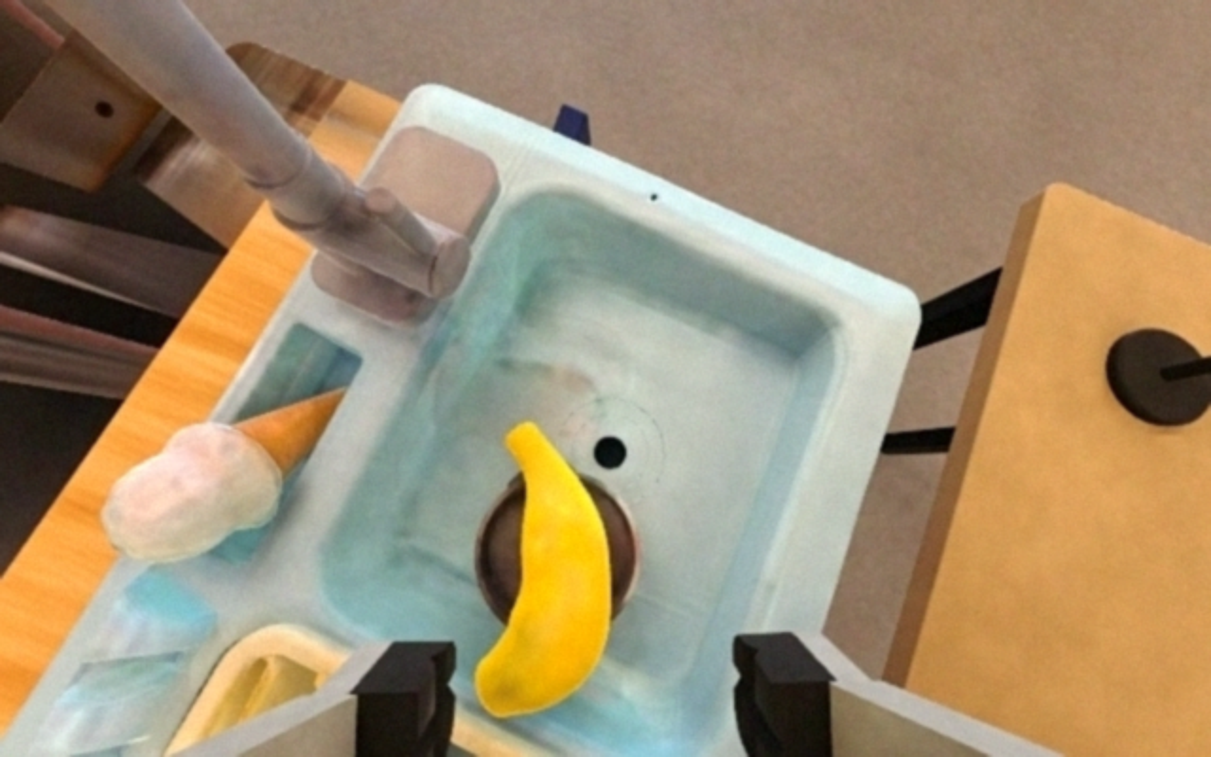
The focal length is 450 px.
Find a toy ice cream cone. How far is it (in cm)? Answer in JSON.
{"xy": [169, 504], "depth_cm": 14.1}
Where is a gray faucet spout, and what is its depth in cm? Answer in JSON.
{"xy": [131, 33], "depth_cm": 8.6}
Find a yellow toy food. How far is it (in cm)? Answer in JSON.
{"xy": [549, 619], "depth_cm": 14.4}
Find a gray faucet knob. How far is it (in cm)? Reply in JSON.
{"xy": [451, 265], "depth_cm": 15.7}
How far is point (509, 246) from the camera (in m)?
0.23
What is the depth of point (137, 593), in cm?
15.5
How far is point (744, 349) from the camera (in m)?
0.26
